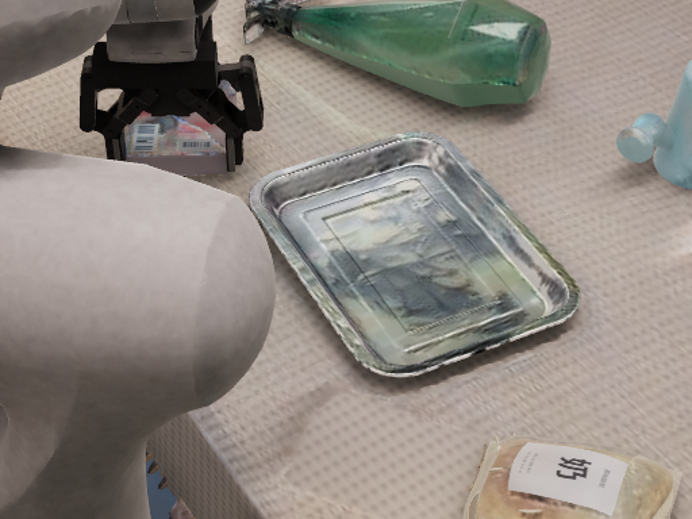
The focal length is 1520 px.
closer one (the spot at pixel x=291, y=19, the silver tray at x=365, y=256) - The silver tray at x=365, y=256
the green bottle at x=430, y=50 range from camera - 1.31m
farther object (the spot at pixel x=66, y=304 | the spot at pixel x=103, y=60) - The spot at pixel x=103, y=60
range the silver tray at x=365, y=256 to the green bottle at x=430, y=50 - 0.22m
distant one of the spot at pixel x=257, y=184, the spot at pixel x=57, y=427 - The spot at pixel x=257, y=184
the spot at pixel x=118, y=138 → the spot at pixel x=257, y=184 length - 0.12m
